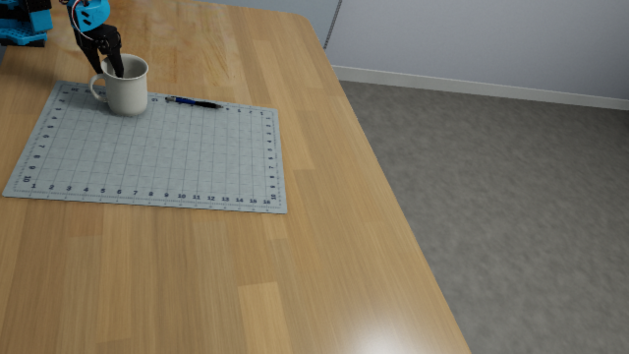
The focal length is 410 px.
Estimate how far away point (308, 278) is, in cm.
68.6
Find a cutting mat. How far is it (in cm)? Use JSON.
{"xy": [208, 161], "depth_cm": 79.6}
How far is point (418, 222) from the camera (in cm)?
189.1
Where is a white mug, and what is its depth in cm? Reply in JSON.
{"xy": [125, 101], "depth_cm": 78.5}
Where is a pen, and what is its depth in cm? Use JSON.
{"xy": [208, 104], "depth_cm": 89.0}
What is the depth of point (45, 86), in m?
0.819
